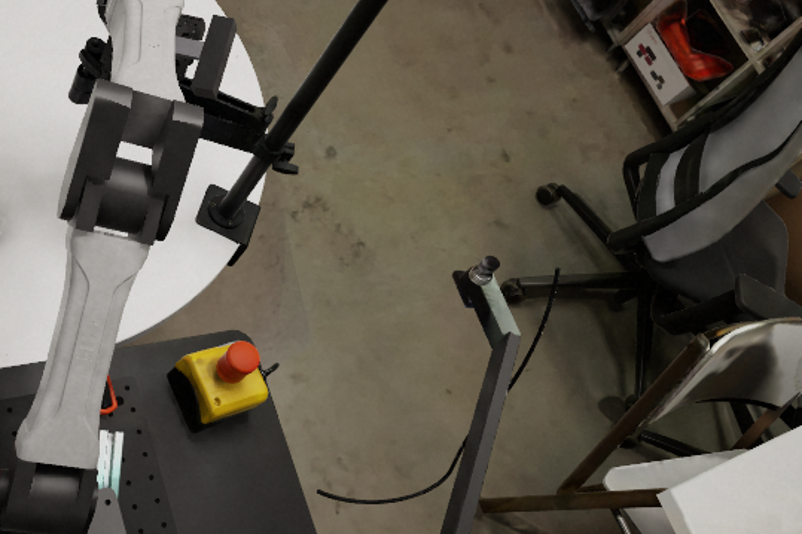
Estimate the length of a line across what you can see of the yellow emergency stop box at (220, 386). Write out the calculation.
Physical span ≈ 8.1 cm
Endpoints: (205, 349), (233, 417)
Span in pixels = √((233 − 205)² + (417 − 349)²) = 74 px
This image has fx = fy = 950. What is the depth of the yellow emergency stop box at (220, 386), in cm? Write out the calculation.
Depth = focal length × physical span / span in pixels = 950 × 8.1 / 74 = 104.0 cm
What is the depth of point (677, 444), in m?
2.408
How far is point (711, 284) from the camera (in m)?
2.259
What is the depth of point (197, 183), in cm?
141.1
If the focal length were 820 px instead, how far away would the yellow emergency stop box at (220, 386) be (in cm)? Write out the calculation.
Depth = focal length × physical span / span in pixels = 820 × 8.1 / 74 = 89.8 cm
